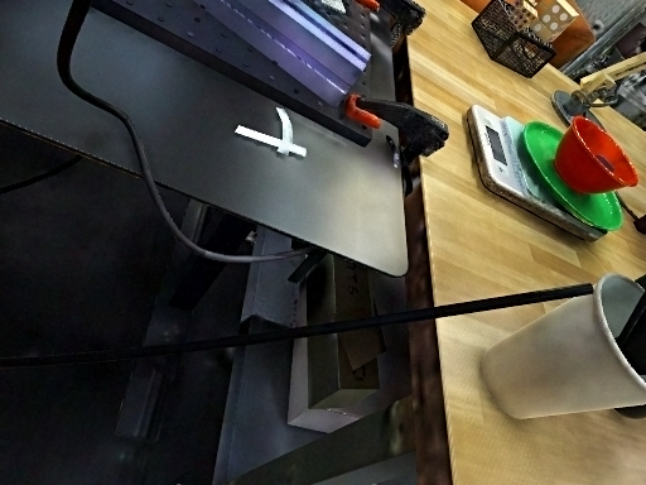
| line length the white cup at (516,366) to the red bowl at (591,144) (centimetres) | 41.4 |
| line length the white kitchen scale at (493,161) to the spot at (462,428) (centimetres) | 33.4 |
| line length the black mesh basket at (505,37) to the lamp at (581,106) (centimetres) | 18.0 |
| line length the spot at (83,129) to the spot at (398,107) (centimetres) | 27.9 |
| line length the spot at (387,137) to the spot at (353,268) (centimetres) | 46.3 |
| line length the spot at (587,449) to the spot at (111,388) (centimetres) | 81.3 |
